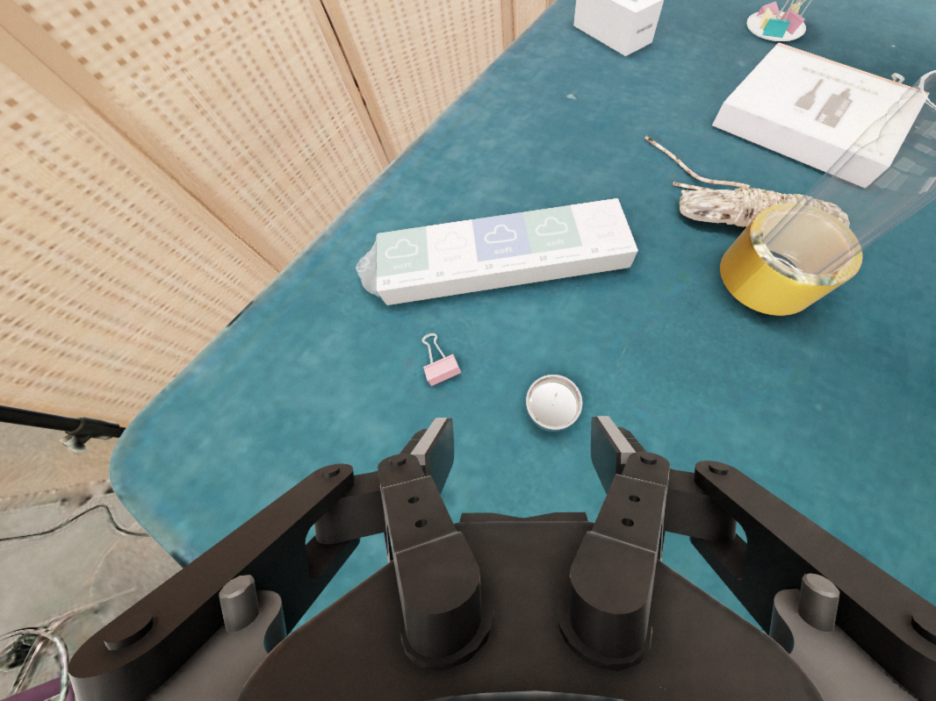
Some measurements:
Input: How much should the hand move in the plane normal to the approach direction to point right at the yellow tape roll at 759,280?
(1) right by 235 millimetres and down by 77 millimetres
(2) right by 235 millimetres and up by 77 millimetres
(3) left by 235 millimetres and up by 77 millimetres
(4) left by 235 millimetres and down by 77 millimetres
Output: 2
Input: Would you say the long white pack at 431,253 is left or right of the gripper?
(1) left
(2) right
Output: 1
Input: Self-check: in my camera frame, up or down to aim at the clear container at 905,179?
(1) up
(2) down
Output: 1
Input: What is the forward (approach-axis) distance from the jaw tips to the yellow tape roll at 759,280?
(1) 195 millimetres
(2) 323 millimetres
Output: 1
